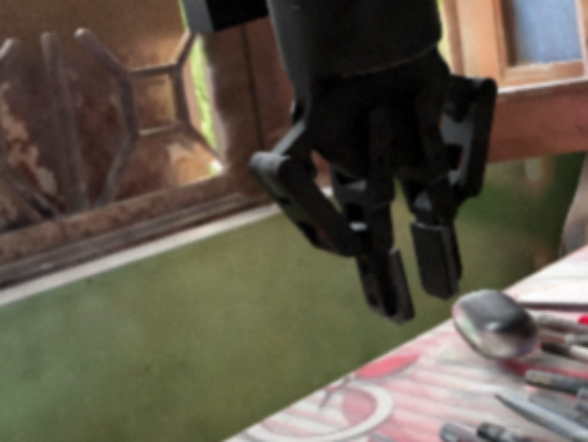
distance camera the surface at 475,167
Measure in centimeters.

51.3

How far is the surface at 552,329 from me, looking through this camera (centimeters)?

65.5

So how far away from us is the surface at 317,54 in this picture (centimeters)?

45.1

